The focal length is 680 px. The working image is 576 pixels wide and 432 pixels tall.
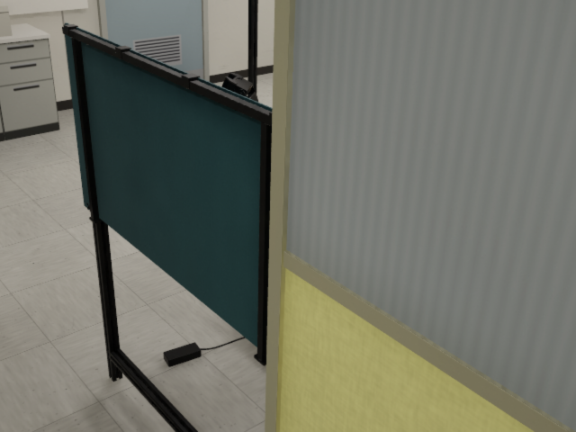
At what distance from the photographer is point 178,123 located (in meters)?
1.655

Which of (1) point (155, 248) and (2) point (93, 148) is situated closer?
(1) point (155, 248)

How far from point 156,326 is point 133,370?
1.527 feet

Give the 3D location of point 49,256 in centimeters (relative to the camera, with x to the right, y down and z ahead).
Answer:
(-120.2, 20.6, 341.0)

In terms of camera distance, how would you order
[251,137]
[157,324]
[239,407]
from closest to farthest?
[251,137] → [239,407] → [157,324]

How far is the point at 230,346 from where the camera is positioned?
2.811 m

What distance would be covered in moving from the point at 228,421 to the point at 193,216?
1.019 m

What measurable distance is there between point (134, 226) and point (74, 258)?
1.519 metres

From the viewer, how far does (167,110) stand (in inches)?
66.09

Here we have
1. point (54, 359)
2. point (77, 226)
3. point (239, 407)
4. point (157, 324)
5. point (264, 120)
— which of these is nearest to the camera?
point (264, 120)

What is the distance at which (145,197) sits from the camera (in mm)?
1914

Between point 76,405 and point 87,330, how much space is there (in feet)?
1.500

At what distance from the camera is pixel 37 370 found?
2642 mm

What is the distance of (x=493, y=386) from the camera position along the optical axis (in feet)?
2.883

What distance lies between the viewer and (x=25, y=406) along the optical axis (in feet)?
8.085

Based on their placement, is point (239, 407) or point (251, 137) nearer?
point (251, 137)

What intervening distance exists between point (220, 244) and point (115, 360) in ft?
3.569

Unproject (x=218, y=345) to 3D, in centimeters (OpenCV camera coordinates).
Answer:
(-29.0, 53.7, 281.9)

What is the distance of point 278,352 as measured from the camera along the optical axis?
126.7 cm

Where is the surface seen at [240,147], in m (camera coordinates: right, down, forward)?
(-0.103, -0.150, 1.471)

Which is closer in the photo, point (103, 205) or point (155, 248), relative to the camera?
point (155, 248)

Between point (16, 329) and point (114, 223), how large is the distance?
1049 mm

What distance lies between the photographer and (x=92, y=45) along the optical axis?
186.7 centimetres
